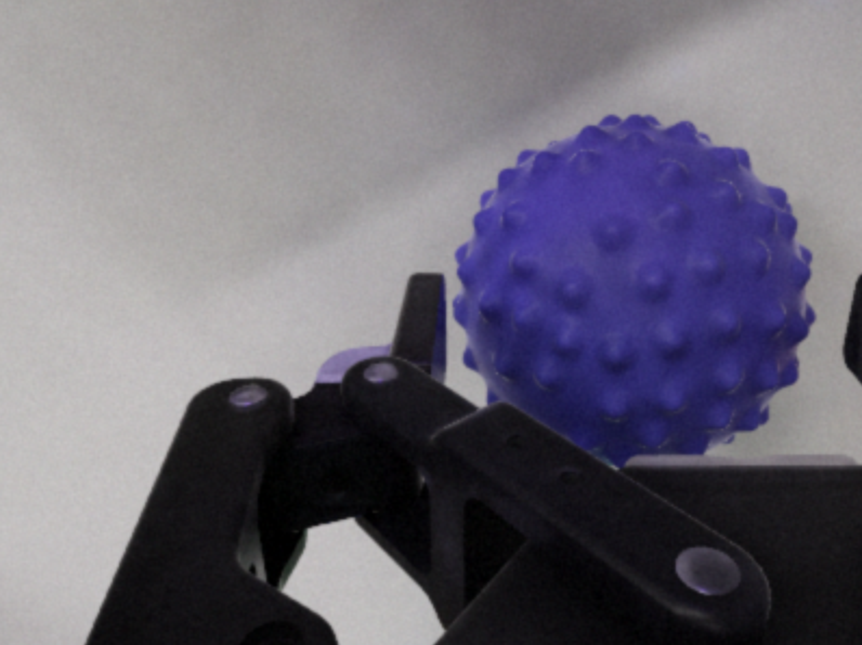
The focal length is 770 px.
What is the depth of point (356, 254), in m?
0.23
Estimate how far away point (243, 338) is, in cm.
24.1
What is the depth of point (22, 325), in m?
0.24
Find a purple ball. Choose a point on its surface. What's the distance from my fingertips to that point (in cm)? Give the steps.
Where the fingertips would meet: pixel (637, 286), depth ≈ 17.3 cm
Purple ball: pixel (622, 330), depth ≈ 14.9 cm
Forward = object depth - fingertip depth = 14.9 - 17.3 = -2.4 cm
Right of the fingertips ≈ -0.7 cm
Down from the fingertips ≈ 0.8 cm
Straight-line distance = √(forward² + right² + down²) = √((-2.4)² + (-0.7)² + 0.8²) = 2.6 cm
